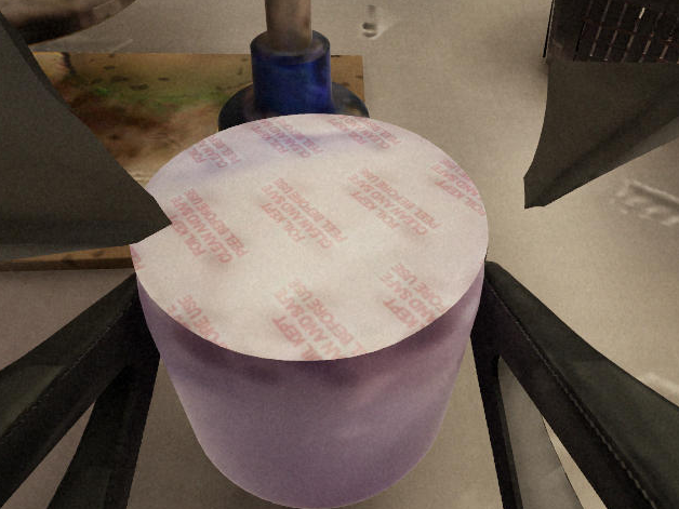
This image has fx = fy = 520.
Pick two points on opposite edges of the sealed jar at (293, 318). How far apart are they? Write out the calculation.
Actual size ~ 7.8 cm
Edges: (250, 492), (344, 115)
Size in the image = sqrt((344 - 250)**2 + (492 - 115)**2) = 389 px
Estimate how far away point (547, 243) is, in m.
0.234
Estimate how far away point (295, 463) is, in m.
0.090
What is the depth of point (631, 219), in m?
0.245
